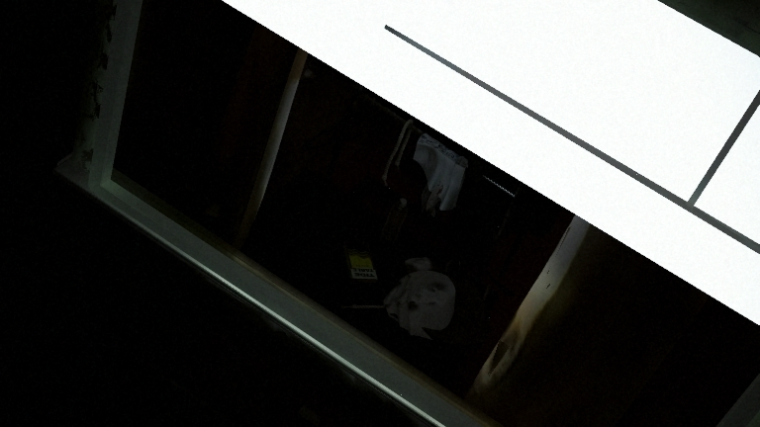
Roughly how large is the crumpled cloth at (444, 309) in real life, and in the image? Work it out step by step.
Physical size ≈ 35.9 cm
Opposite edges: (397, 283), (487, 333)
Apparent size = sqrt((487 - 397)^2 + (333 - 283)^2) = 103 px
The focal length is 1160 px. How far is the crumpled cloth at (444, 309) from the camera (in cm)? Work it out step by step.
Depth = focal length * physical size / apparent size = 1160 * 35.9 / 103 = 404.3 cm
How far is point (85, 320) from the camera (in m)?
3.985
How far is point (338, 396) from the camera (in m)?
4.257
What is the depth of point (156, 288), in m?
4.265
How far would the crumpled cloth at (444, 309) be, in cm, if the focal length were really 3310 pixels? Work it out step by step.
Depth = focal length * physical size / apparent size = 3310 * 35.9 / 103 = 1153.7 cm
